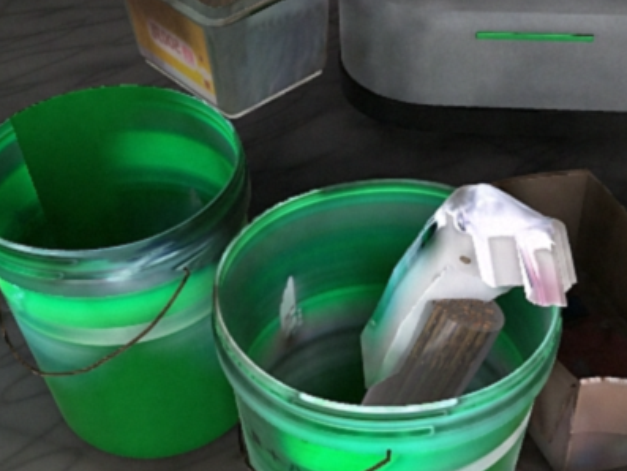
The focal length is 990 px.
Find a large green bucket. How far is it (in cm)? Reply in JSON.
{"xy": [68, 255], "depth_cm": 90.3}
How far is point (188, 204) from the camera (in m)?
1.196
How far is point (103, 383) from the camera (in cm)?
104.5
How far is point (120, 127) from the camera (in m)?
1.136
